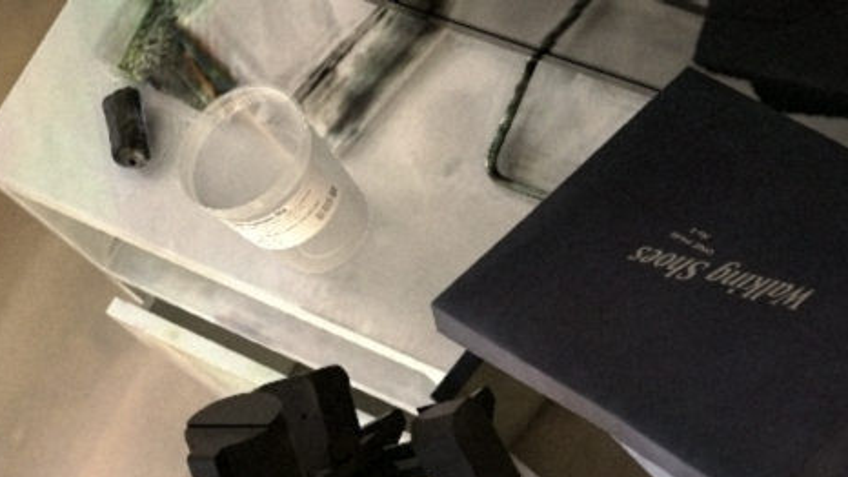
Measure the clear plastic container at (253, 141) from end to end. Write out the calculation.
True size ≈ 16.4 cm
Edges: (209, 105), (327, 270)
Size in pixels = √((327 − 209)² + (270 − 105)²) = 203 px
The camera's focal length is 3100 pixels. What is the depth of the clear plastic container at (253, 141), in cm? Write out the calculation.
Depth = focal length × true size ÷ size in pixels = 3100 × 16.4 ÷ 203 = 250.4 cm
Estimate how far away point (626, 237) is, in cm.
216.2
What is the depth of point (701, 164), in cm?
219.2
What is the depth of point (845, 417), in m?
2.02
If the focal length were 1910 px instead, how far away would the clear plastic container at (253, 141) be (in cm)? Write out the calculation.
Depth = focal length × true size ÷ size in pixels = 1910 × 16.4 ÷ 203 = 154.3 cm
